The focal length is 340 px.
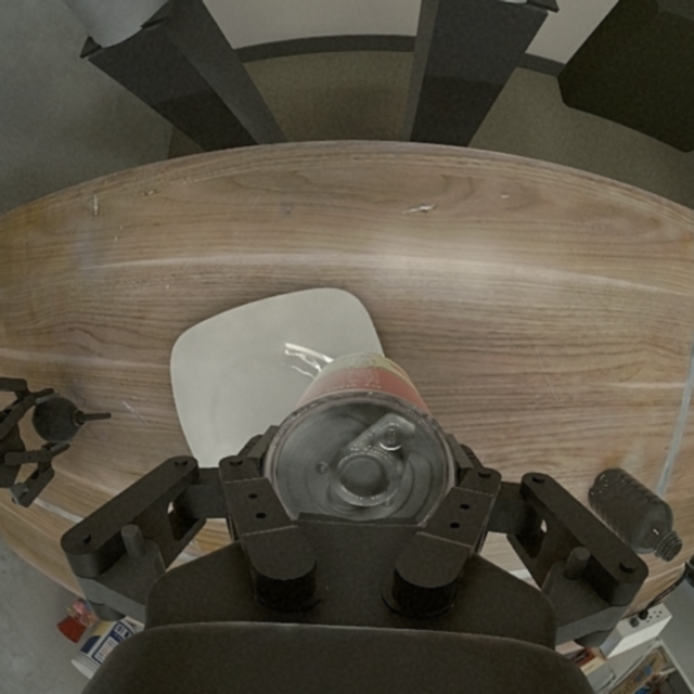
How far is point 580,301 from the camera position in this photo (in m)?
0.272

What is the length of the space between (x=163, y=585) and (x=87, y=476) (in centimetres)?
45.9

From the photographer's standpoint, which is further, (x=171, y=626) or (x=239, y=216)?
(x=239, y=216)

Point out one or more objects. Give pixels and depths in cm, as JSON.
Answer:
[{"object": "plastic bottle", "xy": [656, 535], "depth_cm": 18.1}]

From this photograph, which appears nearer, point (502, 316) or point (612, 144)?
point (502, 316)

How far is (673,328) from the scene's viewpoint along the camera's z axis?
263mm

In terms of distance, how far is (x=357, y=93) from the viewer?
1040mm

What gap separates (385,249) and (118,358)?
11.90 inches

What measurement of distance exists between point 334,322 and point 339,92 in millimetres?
1217

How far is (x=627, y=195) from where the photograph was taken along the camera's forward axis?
24.9cm

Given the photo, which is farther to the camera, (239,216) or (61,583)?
(61,583)

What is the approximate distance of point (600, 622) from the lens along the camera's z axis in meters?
0.044

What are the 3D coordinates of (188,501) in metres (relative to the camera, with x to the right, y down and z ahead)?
(-0.053, 0.051, 0.096)

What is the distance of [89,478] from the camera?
34.9cm

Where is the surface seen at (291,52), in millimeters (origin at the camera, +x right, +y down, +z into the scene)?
(-226, -1194, 1005)

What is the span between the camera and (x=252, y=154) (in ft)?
0.910

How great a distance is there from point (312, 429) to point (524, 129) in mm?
1428

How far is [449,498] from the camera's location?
79 mm
